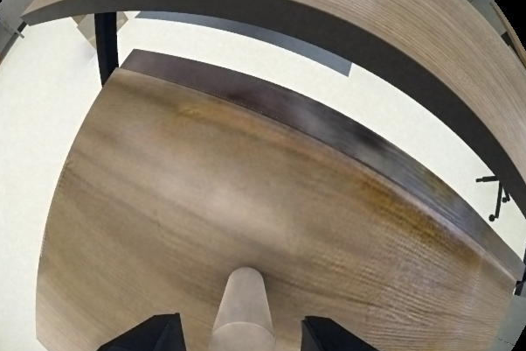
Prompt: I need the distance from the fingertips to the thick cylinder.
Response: 14 mm

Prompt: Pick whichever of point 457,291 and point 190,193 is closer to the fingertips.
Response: point 190,193

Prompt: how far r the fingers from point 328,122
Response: 173 mm

